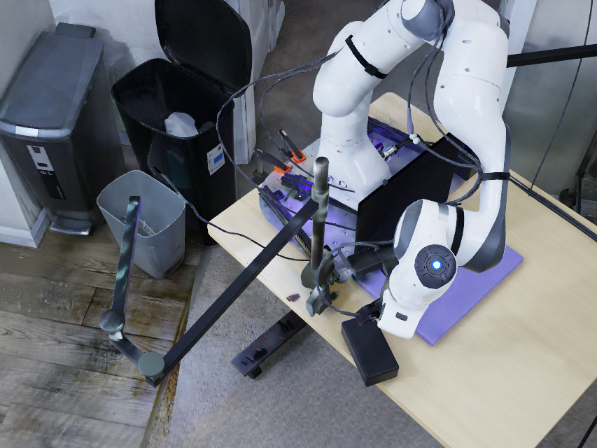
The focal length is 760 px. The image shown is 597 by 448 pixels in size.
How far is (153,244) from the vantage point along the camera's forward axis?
2.459 metres

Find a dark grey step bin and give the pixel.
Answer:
[77,164]

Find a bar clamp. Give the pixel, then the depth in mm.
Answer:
(257, 151), 1986 mm

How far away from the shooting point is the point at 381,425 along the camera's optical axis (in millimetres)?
2356

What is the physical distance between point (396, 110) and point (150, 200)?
980 mm

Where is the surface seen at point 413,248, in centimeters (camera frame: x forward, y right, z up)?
(125.3, 18.8, -4.1)

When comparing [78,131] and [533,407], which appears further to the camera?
[78,131]

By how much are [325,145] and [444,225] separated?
0.611 m

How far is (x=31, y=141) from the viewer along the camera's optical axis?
2294 millimetres

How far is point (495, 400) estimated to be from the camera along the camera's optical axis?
1614 mm

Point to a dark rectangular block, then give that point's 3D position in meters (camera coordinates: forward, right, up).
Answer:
[376, 363], at (1.613, 0.164, -0.294)

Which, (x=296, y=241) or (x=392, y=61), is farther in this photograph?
(x=296, y=241)

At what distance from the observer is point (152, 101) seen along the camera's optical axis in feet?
8.571

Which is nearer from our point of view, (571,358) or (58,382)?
(571,358)

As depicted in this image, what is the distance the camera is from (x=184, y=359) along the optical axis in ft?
8.173

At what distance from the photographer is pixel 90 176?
2576mm

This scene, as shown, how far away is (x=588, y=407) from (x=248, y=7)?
168.8 cm

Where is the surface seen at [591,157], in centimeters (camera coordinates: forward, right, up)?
(259.0, 98.2, 22.2)

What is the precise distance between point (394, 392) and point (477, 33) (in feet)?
2.496

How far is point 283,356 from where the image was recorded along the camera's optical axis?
2.496 m
